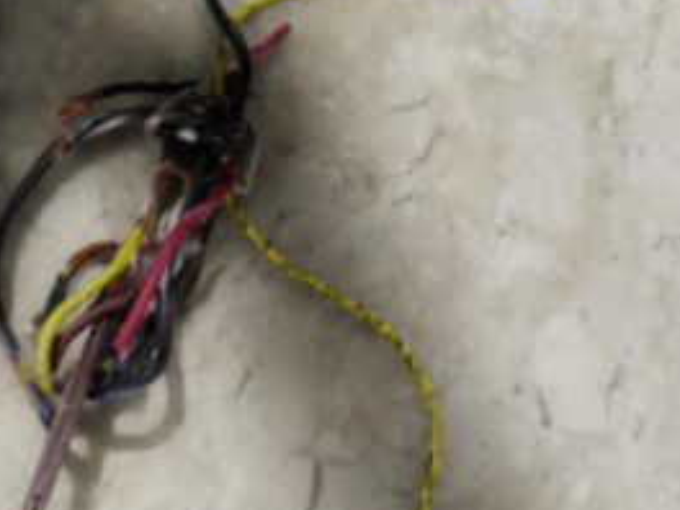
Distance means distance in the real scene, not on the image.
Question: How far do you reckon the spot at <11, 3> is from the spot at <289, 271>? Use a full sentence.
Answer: The segment joining the spot at <11, 3> and the spot at <289, 271> has a length of 12.1 cm.

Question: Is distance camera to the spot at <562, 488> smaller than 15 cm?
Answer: Nope.

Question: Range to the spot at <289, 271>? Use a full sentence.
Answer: The camera is separated from the spot at <289, 271> by 33.4 cm.

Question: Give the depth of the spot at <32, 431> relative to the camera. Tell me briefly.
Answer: The spot at <32, 431> sits 30.9 cm from the camera.

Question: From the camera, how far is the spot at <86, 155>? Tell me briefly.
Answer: The camera depth at the spot at <86, 155> is 33.4 cm.

